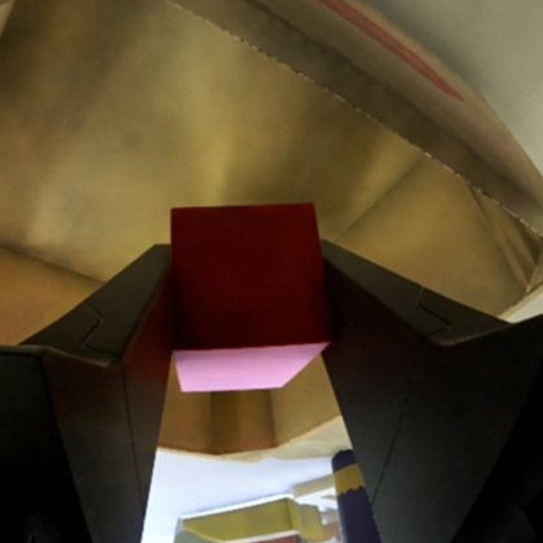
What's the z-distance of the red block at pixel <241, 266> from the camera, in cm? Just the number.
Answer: 9.6
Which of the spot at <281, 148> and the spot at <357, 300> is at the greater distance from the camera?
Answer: spot at <281, 148>
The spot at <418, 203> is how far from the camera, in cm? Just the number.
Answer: 14.8
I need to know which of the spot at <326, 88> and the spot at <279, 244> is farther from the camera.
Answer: spot at <279, 244>
